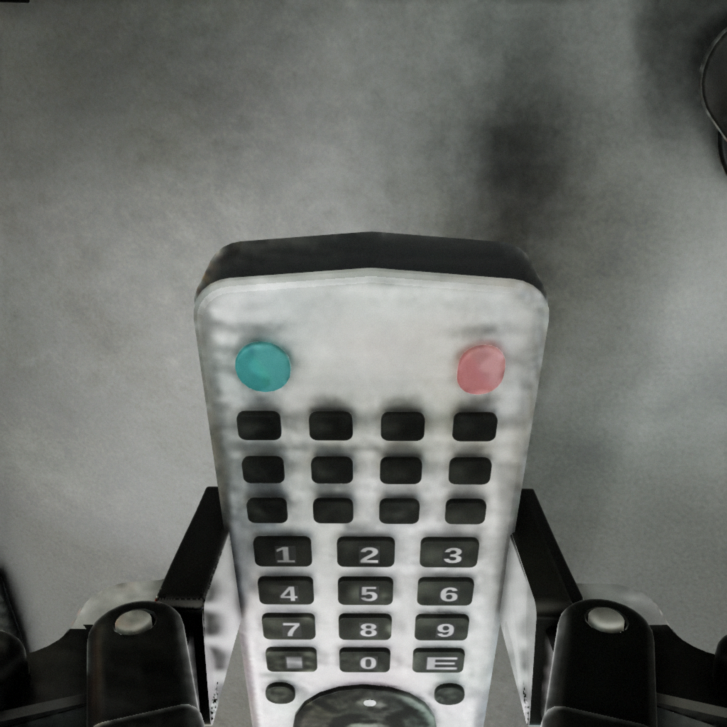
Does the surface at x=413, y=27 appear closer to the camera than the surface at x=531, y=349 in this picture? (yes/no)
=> no
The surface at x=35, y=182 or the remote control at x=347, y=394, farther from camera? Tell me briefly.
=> Looks like the surface at x=35, y=182.
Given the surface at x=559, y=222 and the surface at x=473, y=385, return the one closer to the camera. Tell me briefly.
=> The surface at x=473, y=385, it seems.
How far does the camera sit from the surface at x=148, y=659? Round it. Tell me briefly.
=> 9 centimetres.
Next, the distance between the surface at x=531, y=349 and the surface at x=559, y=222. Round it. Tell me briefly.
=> 13 centimetres or so.
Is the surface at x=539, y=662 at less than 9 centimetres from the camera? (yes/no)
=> no
